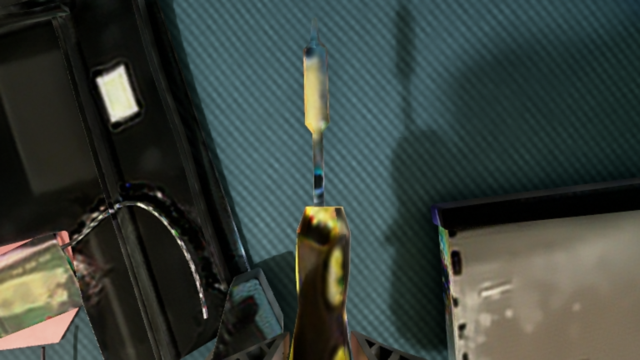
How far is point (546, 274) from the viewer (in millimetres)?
143

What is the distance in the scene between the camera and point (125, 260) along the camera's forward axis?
0.473 ft

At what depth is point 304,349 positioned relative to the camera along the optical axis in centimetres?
9.6

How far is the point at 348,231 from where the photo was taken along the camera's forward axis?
0.10m

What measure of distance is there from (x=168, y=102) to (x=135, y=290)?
8.1 centimetres

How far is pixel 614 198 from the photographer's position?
0.454ft

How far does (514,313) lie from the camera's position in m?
0.14

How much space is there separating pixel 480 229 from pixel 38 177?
190mm

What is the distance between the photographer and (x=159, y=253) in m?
0.15

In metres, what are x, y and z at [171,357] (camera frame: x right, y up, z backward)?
(-0.067, -0.080, -0.153)

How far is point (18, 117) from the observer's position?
0.478 feet

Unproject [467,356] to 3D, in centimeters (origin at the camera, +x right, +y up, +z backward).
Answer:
(6.2, -7.4, -14.2)

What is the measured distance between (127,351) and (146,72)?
0.12m

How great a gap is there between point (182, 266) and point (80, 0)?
0.12 m
